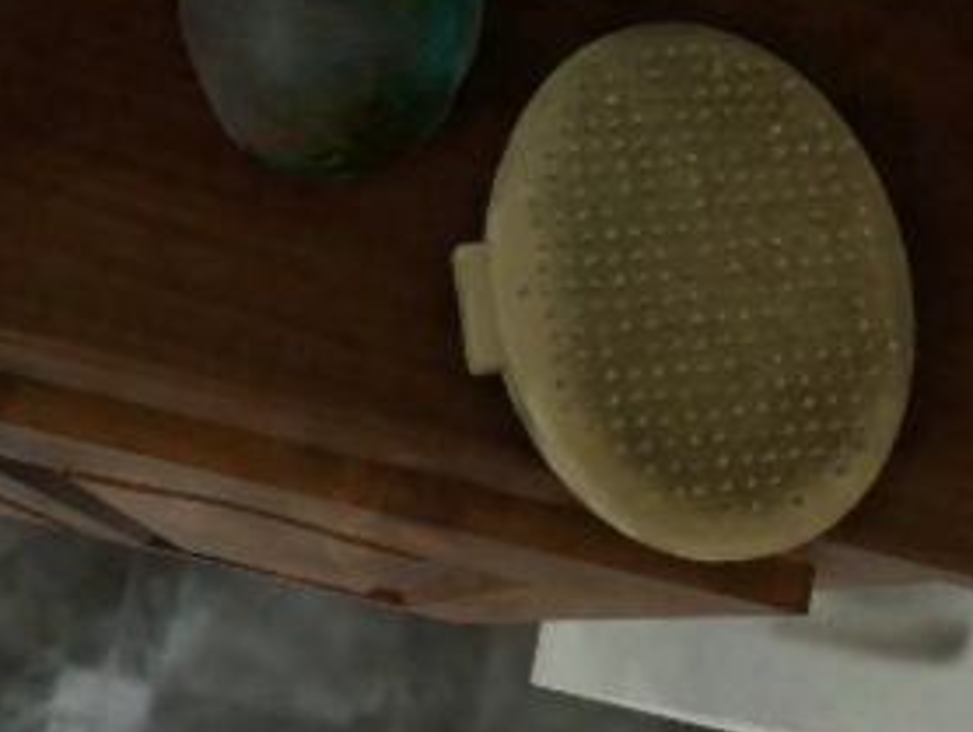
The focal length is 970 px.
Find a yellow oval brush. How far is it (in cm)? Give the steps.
Location: (729, 383)
Opposite edges: (521, 117), (877, 474)
Span in the image = √((877 - 521)² + (474 - 117)²) = 504 px
Actual span ≈ 10.6 cm
Distance from the camera = focal length · actual span / span in the image = 970 · 10.6 / 504 = 20.4 cm
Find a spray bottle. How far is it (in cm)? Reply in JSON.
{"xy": [320, 68], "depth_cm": 17.8}
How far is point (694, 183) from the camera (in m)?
0.206
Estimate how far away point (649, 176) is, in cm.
20.9
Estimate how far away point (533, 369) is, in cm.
20.1
